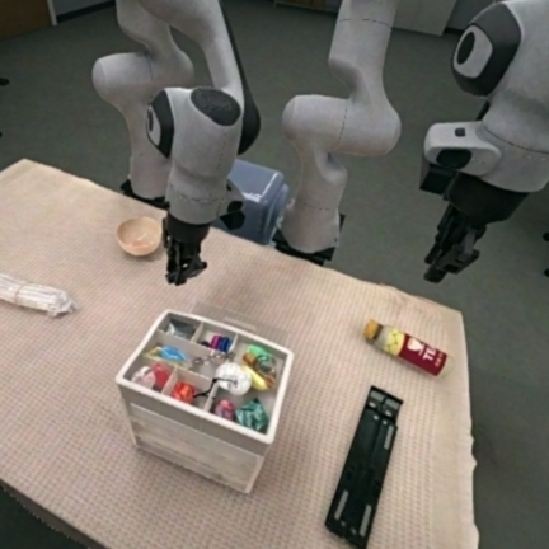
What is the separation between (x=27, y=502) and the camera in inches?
23.29

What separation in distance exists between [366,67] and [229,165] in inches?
16.99

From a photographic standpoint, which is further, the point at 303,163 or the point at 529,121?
the point at 303,163

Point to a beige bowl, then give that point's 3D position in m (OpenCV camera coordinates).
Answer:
(141, 240), at (-0.358, -0.091, 0.951)

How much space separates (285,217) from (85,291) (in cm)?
54.8

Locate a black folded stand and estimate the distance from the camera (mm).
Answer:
[361,472], 676 mm

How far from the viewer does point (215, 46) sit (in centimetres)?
56.2

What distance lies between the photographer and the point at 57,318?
76.5cm

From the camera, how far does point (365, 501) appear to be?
647 millimetres

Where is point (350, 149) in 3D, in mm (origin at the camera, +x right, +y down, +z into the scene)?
(160, -275, 819)

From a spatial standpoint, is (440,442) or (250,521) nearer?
(250,521)

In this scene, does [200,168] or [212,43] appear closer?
[200,168]

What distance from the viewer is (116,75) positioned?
795 mm

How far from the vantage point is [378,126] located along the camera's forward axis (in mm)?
782

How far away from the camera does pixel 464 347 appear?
0.913m

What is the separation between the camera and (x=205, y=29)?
55.5cm

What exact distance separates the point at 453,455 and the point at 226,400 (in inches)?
18.31

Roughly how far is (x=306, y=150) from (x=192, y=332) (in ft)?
1.604

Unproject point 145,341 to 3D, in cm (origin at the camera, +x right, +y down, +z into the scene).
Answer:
(-18.7, 9.5, 52.0)

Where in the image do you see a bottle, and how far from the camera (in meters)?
(439,367), 0.810 meters
